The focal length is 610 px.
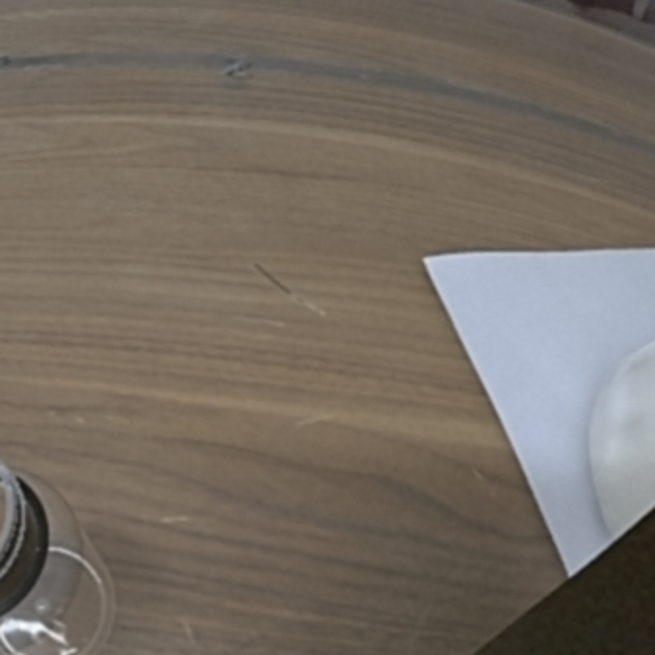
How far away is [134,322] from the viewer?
0.227m

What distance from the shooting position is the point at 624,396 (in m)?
0.212

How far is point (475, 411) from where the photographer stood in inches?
8.79

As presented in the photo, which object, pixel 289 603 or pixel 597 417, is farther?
pixel 597 417

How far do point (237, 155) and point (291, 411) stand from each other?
0.152 m

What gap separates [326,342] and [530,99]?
0.277m

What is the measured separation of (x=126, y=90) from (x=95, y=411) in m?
0.225

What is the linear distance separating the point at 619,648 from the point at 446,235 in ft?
0.833

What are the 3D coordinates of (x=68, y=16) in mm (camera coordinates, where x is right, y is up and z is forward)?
(-188, 254, 412)

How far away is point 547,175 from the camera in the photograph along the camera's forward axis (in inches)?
13.28

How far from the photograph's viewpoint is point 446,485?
0.202 meters

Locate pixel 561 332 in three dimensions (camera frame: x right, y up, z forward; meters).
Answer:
(0.101, 0.001, 0.254)

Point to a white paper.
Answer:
(545, 332)

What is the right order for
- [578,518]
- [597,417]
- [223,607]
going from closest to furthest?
[223,607] < [578,518] < [597,417]

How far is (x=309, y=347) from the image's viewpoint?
230 mm

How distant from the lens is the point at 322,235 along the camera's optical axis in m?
0.271

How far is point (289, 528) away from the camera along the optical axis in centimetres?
18.4

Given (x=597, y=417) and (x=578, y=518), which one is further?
(x=597, y=417)
